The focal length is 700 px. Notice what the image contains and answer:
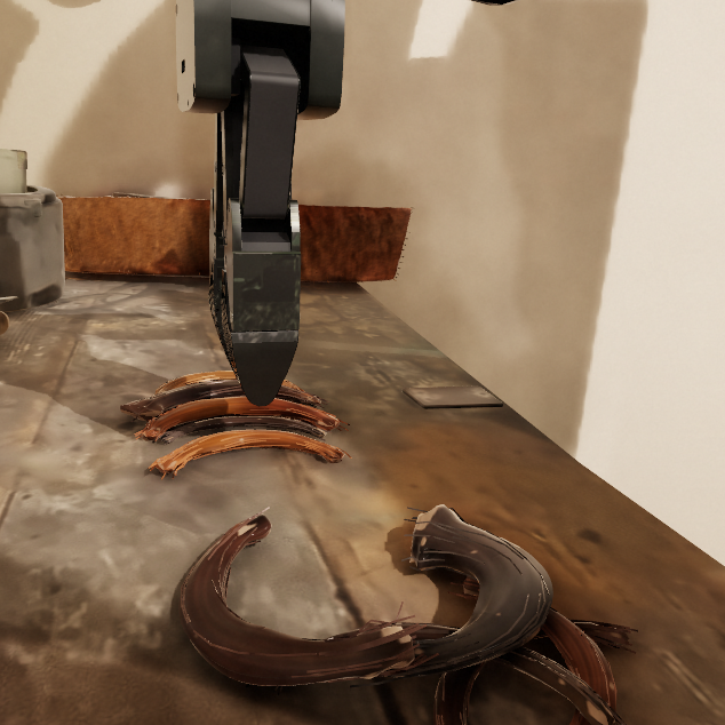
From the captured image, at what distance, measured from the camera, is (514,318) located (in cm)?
92.2

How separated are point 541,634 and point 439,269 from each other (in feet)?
2.284

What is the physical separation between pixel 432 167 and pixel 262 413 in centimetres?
55.1

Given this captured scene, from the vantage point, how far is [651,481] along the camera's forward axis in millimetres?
1066

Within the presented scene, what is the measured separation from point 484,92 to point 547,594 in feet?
2.408

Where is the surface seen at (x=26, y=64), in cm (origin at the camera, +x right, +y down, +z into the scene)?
(-33.5, -29.8, 69.5)

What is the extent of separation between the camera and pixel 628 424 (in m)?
1.022

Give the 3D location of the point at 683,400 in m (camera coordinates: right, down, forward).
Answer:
(0.474, 0.057, 1.035)

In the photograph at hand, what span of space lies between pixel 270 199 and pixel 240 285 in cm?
3.5

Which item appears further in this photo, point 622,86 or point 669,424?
point 669,424

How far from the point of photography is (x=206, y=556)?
0.228 m

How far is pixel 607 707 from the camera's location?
0.164 metres

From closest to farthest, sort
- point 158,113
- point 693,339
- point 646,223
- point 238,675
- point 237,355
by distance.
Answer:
1. point 238,675
2. point 237,355
3. point 158,113
4. point 646,223
5. point 693,339

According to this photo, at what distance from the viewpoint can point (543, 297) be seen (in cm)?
92.4

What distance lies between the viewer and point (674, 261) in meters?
0.959

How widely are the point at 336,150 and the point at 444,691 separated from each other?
70.2 centimetres

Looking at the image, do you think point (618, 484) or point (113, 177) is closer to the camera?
point (113, 177)

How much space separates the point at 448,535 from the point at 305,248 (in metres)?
0.503

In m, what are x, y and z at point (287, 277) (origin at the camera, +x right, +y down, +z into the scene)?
(-0.030, -0.034, 0.278)

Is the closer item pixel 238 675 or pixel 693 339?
pixel 238 675

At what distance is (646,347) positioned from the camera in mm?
990

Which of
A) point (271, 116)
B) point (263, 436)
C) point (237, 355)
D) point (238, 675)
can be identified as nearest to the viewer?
point (238, 675)

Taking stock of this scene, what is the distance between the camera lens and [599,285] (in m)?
0.940
